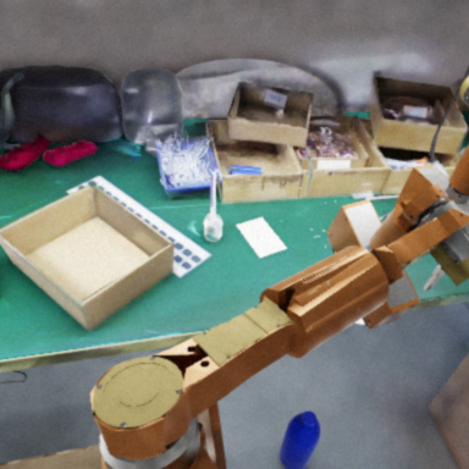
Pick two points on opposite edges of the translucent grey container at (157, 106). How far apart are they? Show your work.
True size ≈ 13.0 cm
Edges: (120, 106), (183, 106)
Apparent size = 183 - 120 = 63 px
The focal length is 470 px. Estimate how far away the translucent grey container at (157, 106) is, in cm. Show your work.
Distance from the camera = focal length * true size / apparent size = 470 * 13.0 / 63 = 97.0 cm
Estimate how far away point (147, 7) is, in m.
0.99
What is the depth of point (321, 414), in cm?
146.6
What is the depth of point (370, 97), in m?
1.21
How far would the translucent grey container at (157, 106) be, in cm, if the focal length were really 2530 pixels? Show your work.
Distance from the camera = focal length * true size / apparent size = 2530 * 13.0 / 63 = 522.1 cm
